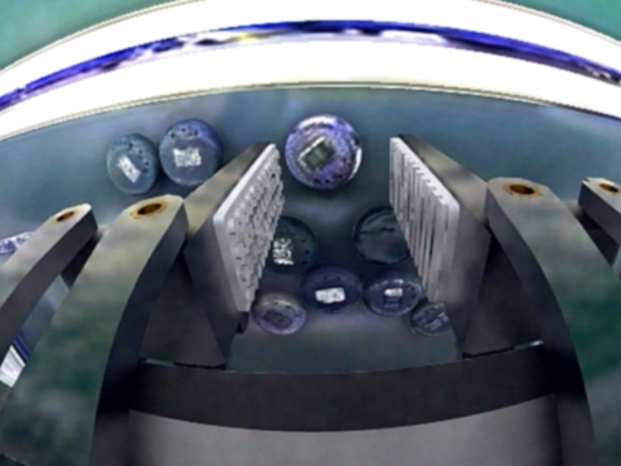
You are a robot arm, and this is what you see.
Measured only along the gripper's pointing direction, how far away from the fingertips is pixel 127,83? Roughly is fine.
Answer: 2 cm
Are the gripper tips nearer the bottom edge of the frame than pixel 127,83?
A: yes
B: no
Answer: A
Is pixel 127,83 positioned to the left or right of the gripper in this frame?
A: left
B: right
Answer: A
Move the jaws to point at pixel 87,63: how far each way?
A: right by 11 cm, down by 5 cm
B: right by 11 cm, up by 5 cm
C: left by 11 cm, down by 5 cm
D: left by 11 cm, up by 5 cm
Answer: D
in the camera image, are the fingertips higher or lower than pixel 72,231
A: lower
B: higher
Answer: B
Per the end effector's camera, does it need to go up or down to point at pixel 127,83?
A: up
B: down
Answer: A
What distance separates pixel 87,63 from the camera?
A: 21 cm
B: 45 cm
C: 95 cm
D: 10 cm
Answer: D
